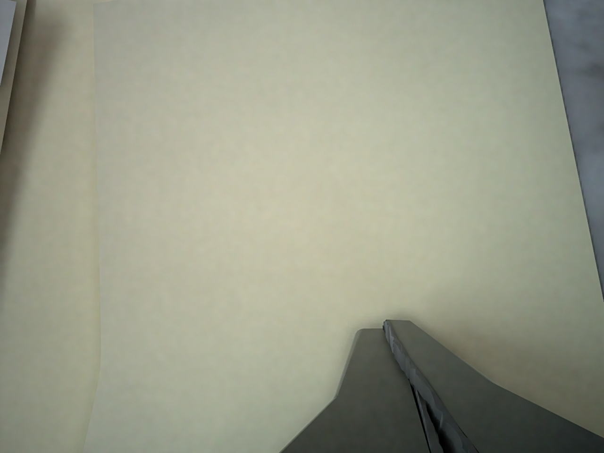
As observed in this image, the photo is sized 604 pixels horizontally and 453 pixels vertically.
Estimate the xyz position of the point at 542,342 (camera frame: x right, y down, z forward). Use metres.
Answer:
(0.040, 0.019, 0.118)

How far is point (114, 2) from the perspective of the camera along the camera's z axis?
14.5 centimetres

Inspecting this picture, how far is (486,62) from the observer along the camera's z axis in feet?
0.47

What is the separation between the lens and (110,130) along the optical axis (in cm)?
13.2

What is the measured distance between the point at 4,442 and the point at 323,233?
6.1 centimetres

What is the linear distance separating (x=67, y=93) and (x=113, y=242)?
0.03 metres

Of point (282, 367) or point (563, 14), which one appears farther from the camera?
point (563, 14)

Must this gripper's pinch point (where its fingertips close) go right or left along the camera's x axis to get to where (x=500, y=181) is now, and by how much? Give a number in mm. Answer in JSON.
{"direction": "right", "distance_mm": 25}

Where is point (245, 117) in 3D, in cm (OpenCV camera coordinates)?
(-1.1, -2.1, 13.4)

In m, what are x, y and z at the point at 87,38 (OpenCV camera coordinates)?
(-0.043, -0.037, 0.141)

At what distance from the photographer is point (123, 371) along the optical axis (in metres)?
0.11

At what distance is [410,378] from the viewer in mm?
78

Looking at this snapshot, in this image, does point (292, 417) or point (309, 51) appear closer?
point (292, 417)

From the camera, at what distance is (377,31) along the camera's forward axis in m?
0.14

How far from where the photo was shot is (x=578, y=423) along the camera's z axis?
113 mm

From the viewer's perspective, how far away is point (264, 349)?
0.12m

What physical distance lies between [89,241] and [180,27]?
48 millimetres

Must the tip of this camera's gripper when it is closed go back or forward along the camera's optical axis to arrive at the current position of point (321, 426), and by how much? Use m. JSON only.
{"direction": "back", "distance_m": 0.043}

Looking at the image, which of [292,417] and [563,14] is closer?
[292,417]

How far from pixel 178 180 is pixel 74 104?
0.087 ft

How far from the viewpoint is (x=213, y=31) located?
14.3 cm

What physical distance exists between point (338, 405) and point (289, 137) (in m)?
0.07

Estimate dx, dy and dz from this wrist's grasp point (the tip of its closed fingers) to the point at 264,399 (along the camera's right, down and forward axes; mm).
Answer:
(-18, 8, 5)

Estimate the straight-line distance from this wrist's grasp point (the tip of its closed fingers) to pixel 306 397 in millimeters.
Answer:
15
